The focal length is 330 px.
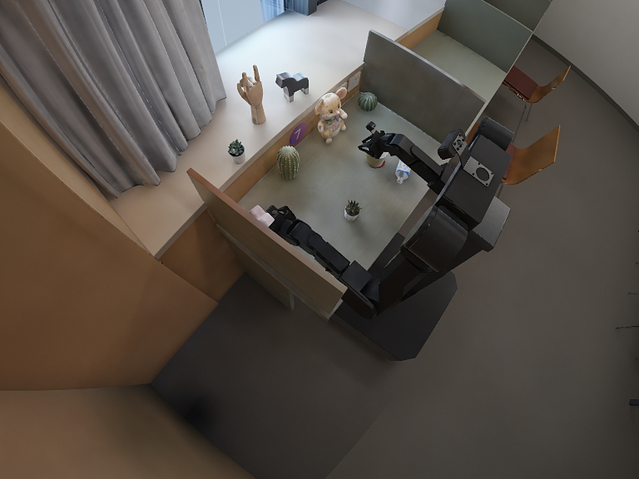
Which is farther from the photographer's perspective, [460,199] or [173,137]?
[173,137]

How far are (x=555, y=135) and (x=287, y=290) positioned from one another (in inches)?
71.68

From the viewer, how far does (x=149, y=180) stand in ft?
3.57

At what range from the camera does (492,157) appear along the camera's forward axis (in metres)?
0.76

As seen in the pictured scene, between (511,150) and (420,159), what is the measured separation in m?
1.30

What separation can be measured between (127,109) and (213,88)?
1.515 feet

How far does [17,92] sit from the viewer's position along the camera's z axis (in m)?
0.54

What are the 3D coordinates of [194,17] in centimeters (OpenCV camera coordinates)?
(-42.7, -75.6, 88.5)

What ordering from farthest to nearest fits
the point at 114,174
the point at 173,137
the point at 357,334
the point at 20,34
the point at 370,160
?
the point at 357,334 → the point at 370,160 → the point at 173,137 → the point at 114,174 → the point at 20,34

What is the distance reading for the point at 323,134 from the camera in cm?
144.6

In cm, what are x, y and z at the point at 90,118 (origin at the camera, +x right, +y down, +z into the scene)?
(-68.2, -36.0, 76.4)

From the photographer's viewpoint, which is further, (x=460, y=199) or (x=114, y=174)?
(x=114, y=174)

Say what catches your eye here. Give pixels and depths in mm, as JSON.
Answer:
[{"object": "small potted succulent", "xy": [235, 146], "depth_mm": 1115}, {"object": "cream plush mouse toy", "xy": [326, 128], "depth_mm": 1427}, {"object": "wooden hand model", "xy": [257, 111], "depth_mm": 1198}]

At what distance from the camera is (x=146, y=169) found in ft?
3.36

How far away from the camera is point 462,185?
724mm

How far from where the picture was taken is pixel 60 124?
28.44 inches

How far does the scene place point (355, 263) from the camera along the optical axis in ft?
3.37

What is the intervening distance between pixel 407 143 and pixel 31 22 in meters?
1.22
